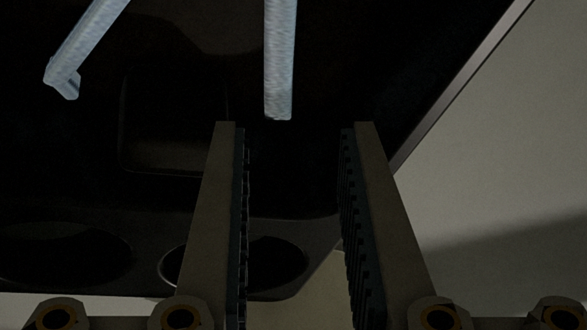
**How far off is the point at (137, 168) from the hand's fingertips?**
Approximately 0.118 m

